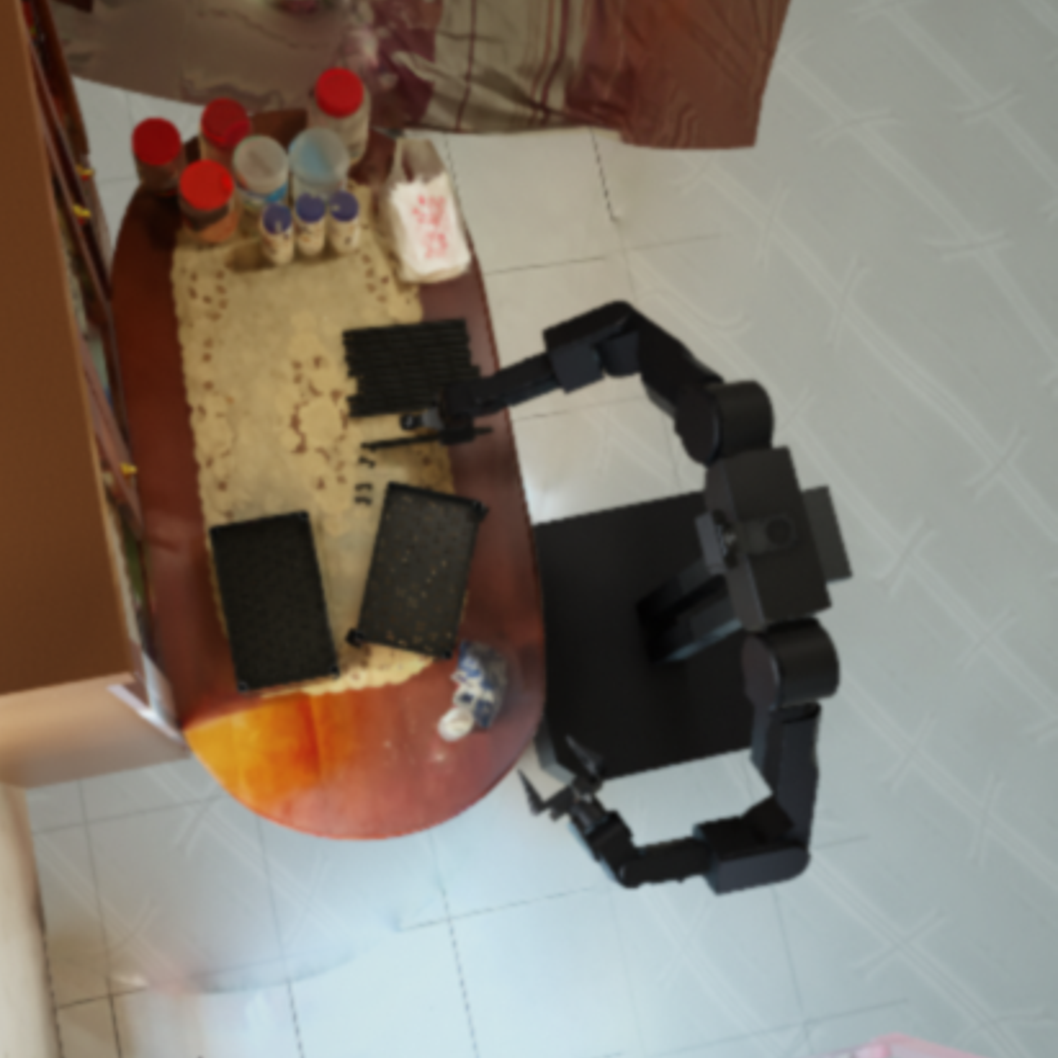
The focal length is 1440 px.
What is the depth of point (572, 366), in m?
2.548
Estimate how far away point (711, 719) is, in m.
3.253
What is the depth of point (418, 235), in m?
2.834
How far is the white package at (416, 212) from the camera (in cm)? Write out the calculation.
Physical size ≈ 27.2 cm
Edges: (396, 151), (440, 283)
Apparent size = √((440 − 396)² + (283 − 151)²) = 139 px
Depth = focal length × physical size ÷ apparent size = 1440 × 27.2 ÷ 139 = 281.8 cm
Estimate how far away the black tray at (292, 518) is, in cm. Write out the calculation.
Physical size ≈ 32.0 cm
Edges: (257, 517), (289, 684)
Apparent size = √((289 − 257)² + (684 − 517)²) = 170 px
Depth = focal length × physical size ÷ apparent size = 1440 × 32.0 ÷ 170 = 271.1 cm
